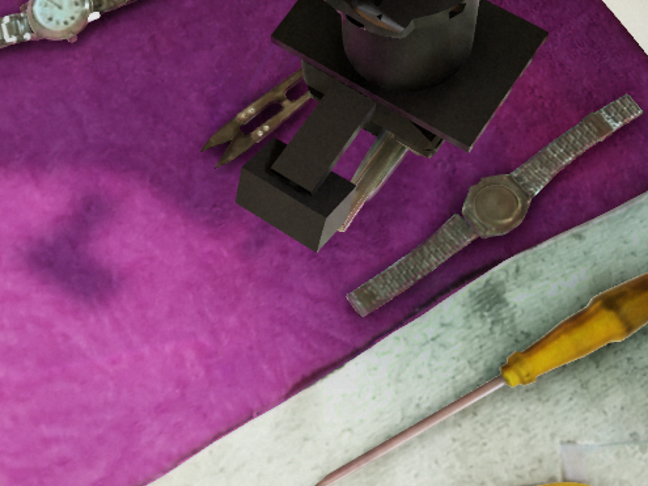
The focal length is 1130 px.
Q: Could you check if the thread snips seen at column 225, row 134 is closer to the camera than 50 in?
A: yes
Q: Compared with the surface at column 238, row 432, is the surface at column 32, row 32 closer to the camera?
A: no
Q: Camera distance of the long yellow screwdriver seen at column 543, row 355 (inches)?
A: 23.0 in
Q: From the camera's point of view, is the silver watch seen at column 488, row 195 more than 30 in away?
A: no
